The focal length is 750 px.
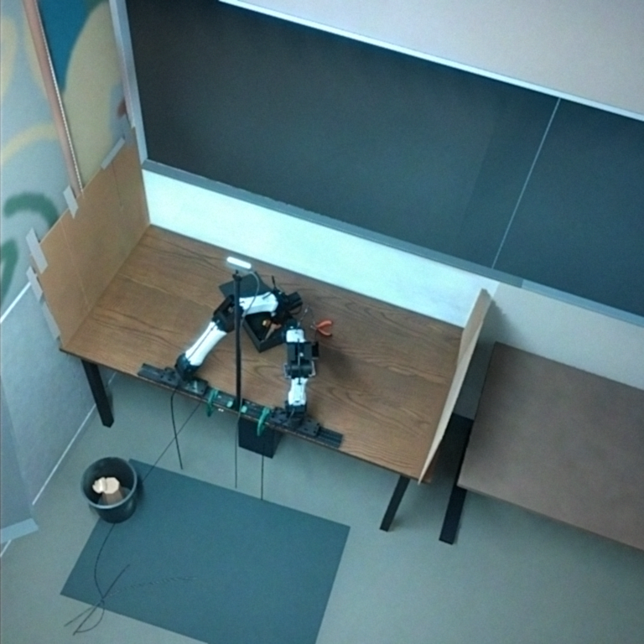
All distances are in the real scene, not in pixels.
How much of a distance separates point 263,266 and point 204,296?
332 mm

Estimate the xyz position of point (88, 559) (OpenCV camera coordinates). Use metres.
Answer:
(-1.073, 1.092, 3.423)

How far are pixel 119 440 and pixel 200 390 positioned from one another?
3.034ft

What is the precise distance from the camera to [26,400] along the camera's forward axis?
10.160ft

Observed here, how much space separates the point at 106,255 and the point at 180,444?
42.06 inches

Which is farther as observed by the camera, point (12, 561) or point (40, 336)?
point (12, 561)

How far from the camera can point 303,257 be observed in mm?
3467

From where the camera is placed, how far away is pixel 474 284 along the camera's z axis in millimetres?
3215

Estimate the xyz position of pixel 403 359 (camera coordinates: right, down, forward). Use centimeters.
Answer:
(36.5, 16.7, 332.6)

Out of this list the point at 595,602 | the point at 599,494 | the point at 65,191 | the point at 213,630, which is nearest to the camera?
the point at 65,191

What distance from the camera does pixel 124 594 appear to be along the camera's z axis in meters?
3.35

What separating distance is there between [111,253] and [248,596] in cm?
167.4

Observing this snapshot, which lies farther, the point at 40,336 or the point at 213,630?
the point at 213,630

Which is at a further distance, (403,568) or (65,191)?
(403,568)

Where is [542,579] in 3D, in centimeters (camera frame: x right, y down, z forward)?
(104.9, 122.4, 355.0)

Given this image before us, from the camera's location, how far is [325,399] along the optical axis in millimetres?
3173

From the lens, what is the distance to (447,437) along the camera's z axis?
395.1 centimetres

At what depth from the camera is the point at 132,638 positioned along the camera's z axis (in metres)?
3.25

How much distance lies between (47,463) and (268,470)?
1056mm

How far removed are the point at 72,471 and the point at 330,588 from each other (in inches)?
54.34

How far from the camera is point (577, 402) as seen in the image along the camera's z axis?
10.727 feet

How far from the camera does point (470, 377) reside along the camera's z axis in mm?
3741

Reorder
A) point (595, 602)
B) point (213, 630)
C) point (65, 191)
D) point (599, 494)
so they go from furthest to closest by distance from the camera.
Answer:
point (595, 602), point (213, 630), point (599, 494), point (65, 191)
